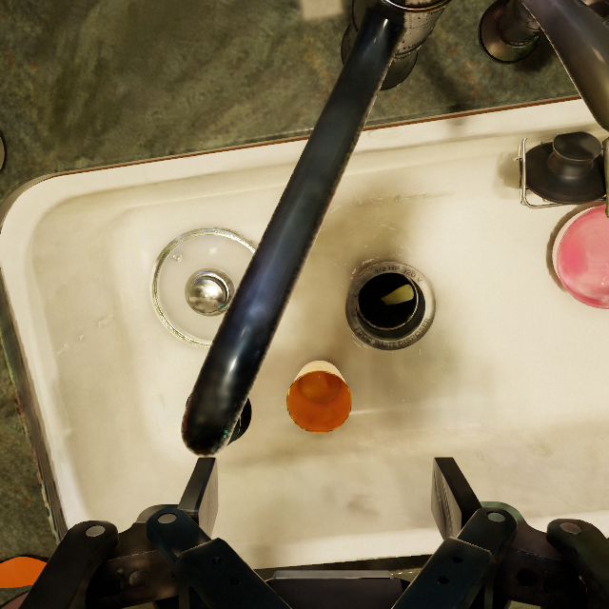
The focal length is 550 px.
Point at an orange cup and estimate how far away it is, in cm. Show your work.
Location: (319, 407)
Endpoints: (296, 376), (343, 423)
Apparent size = √((343 − 296)² + (423 − 376)²) = 66 px
Physical size ≈ 7.9 cm
Distance = focal length × physical size ÷ apparent size = 550 × 7.9 ÷ 66 = 65.8 cm
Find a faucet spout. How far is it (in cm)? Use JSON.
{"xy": [273, 288], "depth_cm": 21.8}
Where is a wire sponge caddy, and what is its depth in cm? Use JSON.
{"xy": [523, 183], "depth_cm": 51.5}
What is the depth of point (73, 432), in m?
0.579
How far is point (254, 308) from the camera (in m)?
0.214
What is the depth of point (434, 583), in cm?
12.3
